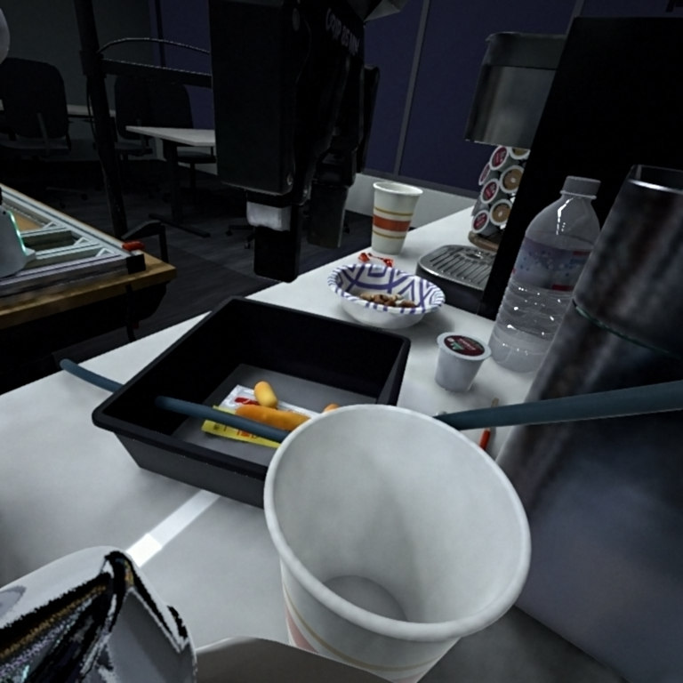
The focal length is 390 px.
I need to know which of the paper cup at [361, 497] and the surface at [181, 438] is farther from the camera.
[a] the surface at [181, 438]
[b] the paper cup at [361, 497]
a
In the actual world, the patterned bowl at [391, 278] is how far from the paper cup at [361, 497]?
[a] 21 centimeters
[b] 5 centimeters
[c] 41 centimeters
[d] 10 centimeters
c
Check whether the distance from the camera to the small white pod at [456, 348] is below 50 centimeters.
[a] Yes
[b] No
a
